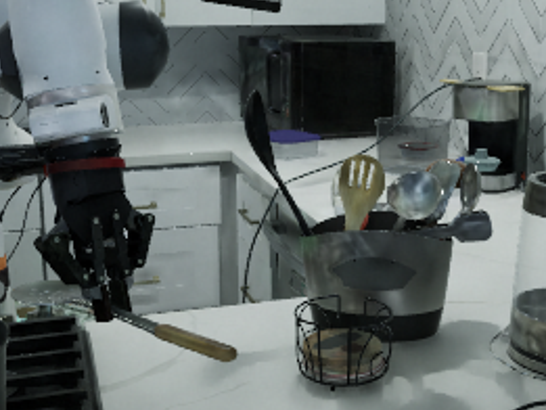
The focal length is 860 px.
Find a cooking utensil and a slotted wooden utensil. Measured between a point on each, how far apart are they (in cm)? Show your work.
Cooking utensil: pixel (176, 337), depth ≈ 80.0 cm
Slotted wooden utensil: pixel (360, 197), depth ≈ 110.2 cm
Difference in the image plane ≈ 22.5 cm
Depth difference = 110.2 − 80.0 = 30.2 cm
Straight-line distance = √(difference in the image plane² + depth difference²) = √(22.5² + 30.2²) = 37.7 cm
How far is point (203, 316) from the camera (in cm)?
127.0
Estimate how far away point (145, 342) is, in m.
1.178
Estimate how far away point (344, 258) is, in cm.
115.2
